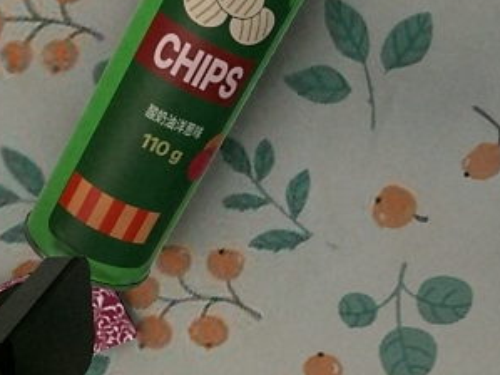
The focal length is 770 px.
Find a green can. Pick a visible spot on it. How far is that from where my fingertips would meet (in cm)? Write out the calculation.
Where the fingertips would meet: at (312, 287), depth ≈ 15.5 cm
Green can: at (121, 211), depth ≈ 35.5 cm
Ahead = object depth - fingertip depth = 35.5 - 15.5 = 20.0 cm
Right of the fingertips ≈ -8.4 cm
Down from the fingertips ≈ 1.0 cm
Total distance = √(ahead² + right² + down²) = √(20.0² + (-8.4)² + 1.0²) = 21.7 cm
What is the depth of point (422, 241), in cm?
42.3
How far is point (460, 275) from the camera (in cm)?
42.6
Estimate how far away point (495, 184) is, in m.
0.41
